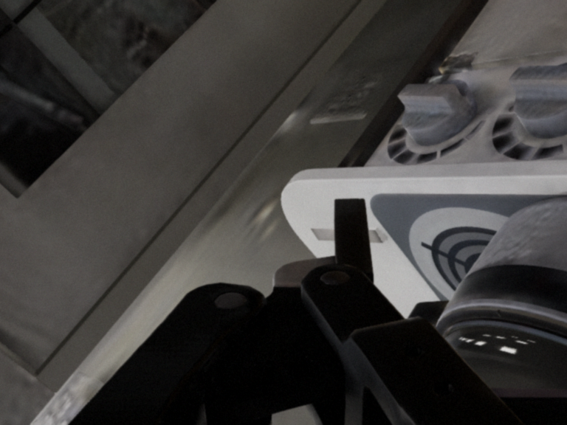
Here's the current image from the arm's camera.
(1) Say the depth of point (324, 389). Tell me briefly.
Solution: The camera sees point (324, 389) at a depth of 12.2 centimeters.
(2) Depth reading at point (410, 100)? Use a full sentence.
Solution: As far as I can tell, point (410, 100) is 37.4 centimeters from the camera.
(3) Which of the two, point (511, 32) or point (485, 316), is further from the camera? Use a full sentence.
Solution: Measured from the camera, the farther of point (511, 32) and point (485, 316) is point (511, 32).
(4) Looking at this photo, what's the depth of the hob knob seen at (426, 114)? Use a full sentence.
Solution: The hob knob seen at (426, 114) sits 36.7 centimeters from the camera.
